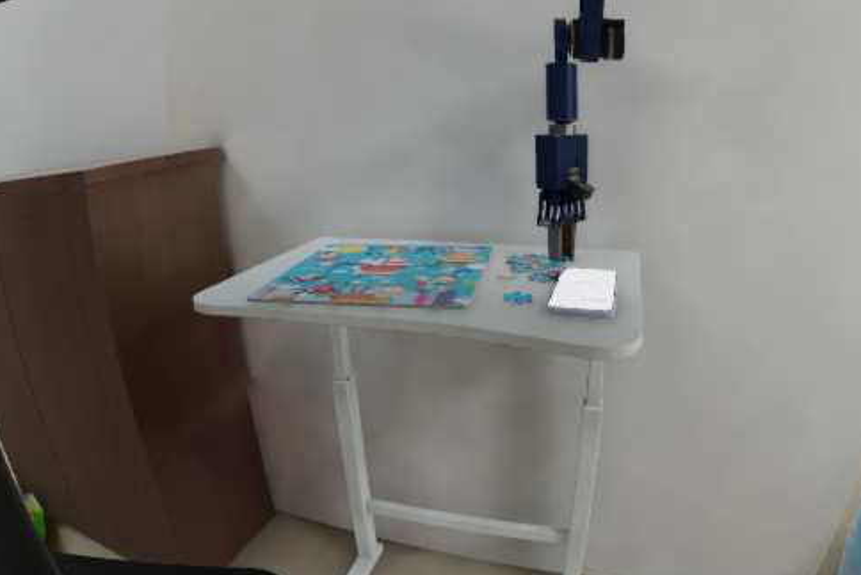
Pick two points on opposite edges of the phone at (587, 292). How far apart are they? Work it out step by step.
Real span: about 8.0 cm
Edges: (551, 290), (615, 294)
Apparent span = sqrt((615 - 551)^2 + (294 - 290)^2) = 64 px
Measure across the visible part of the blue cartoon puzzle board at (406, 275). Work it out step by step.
Real span: about 30.0 cm
Edges: (281, 274), (480, 277)
Apparent span = sqrt((480 - 281)^2 + (277 - 274)^2) = 199 px
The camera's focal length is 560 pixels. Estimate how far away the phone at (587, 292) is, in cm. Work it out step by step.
Depth = focal length * real span / apparent span = 560 * 8.0 / 64 = 70.0 cm
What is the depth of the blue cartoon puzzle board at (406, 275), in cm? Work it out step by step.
Depth = focal length * real span / apparent span = 560 * 30.0 / 199 = 84.4 cm
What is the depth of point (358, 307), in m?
0.68
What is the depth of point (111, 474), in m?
1.03
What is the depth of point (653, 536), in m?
1.05
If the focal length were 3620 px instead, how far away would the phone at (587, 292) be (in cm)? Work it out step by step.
Depth = focal length * real span / apparent span = 3620 * 8.0 / 64 = 452.5 cm
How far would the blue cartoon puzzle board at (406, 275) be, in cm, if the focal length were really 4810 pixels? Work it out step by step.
Depth = focal length * real span / apparent span = 4810 * 30.0 / 199 = 725.1 cm
